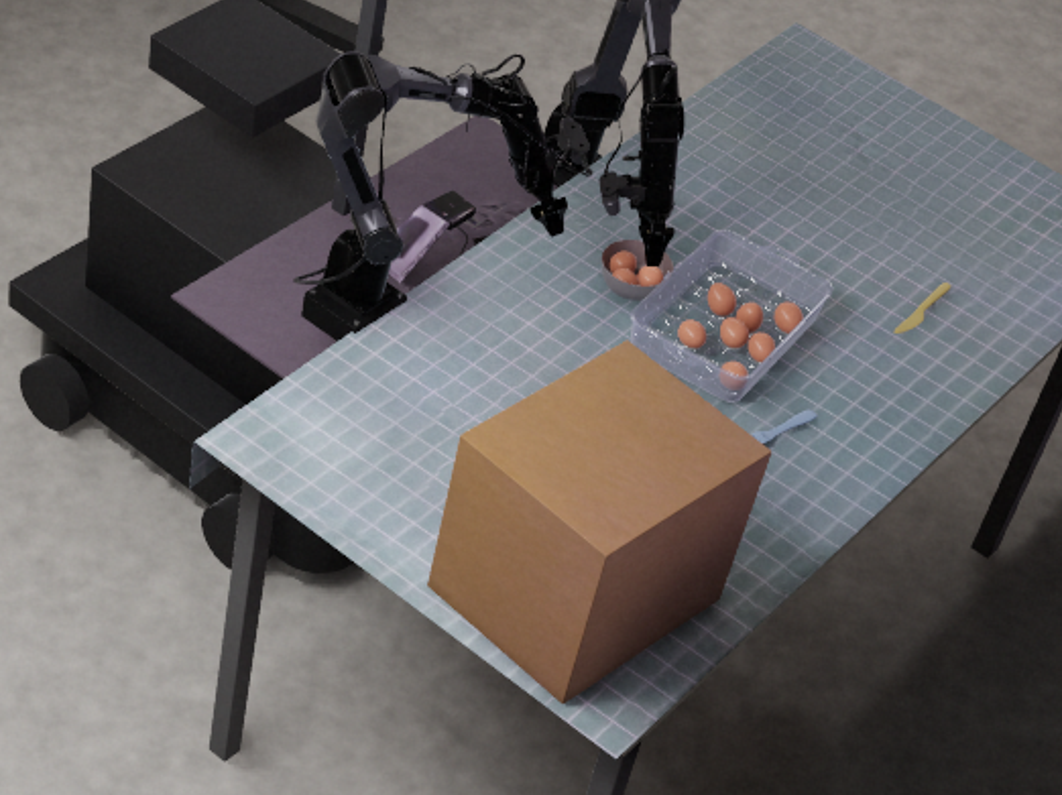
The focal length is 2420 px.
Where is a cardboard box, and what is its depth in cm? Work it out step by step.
Pixel: (558, 499)
Edge pixels: (486, 636), (697, 394)
Size in the image = sqrt((697 - 486)^2 + (636 - 394)^2) = 321 px
Actual size: about 43.9 cm
Distance = focal length * actual size / size in the image = 2420 * 43.9 / 321 = 331.0 cm
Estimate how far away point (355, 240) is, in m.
3.738
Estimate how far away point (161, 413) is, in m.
4.387
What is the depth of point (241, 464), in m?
3.552
